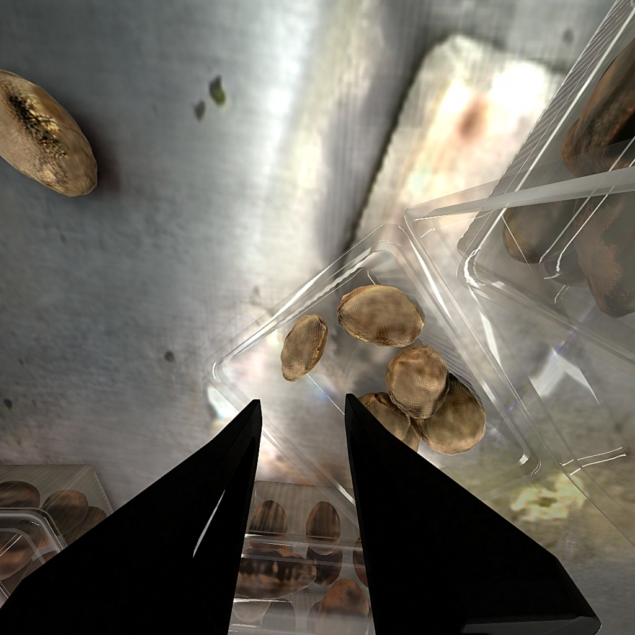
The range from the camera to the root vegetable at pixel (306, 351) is 142 mm.
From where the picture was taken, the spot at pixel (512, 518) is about 226 mm away.
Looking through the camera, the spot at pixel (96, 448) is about 219 mm away.
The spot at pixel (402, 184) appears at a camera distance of 144 mm.
